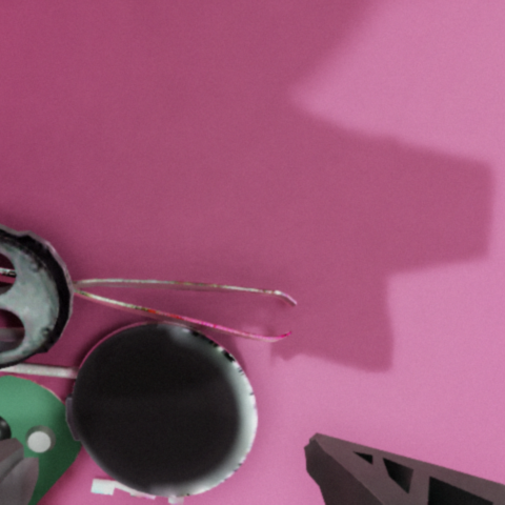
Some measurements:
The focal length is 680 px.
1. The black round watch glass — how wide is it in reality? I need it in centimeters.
4.0
